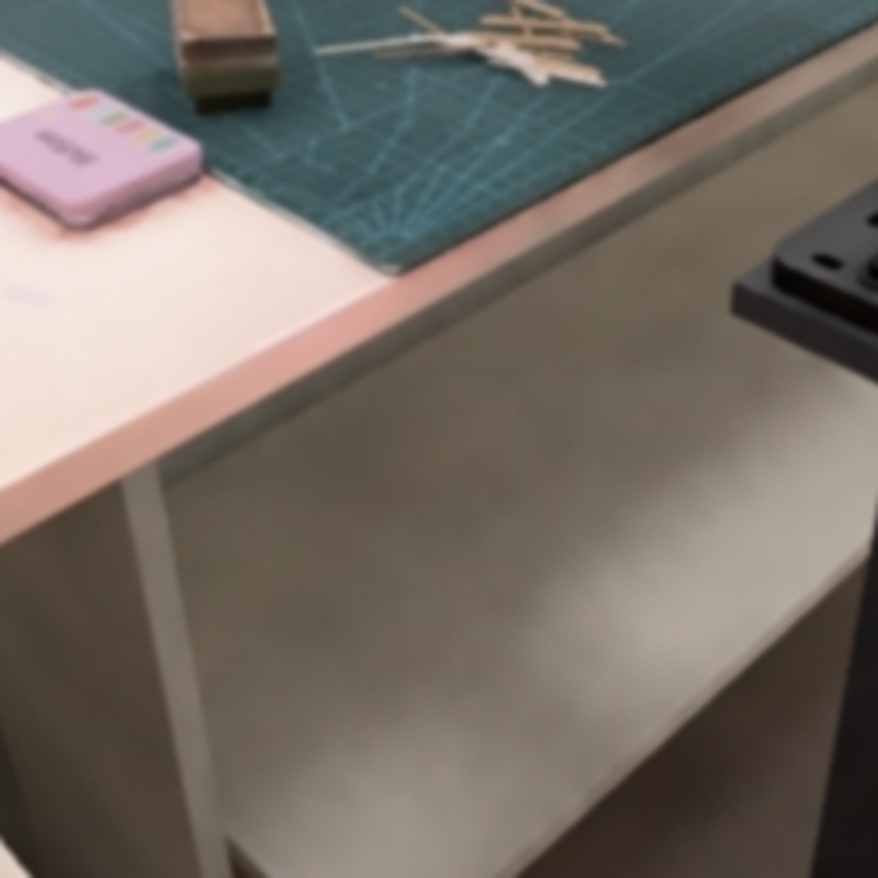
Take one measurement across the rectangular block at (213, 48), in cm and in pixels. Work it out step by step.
True size ≈ 3.8 cm
Opposite edges: (175, 53), (275, 40)
Apparent size = sqrt((275 - 175)^2 + (53 - 40)^2) = 101 px
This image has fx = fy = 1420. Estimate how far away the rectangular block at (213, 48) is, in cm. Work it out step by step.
Depth = focal length * true size / apparent size = 1420 * 3.8 / 101 = 53.4 cm
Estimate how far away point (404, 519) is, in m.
0.952
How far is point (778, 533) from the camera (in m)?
0.929
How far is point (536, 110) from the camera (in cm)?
55.3
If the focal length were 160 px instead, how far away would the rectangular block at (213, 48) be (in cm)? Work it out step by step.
Depth = focal length * true size / apparent size = 160 * 3.8 / 101 = 6.0 cm
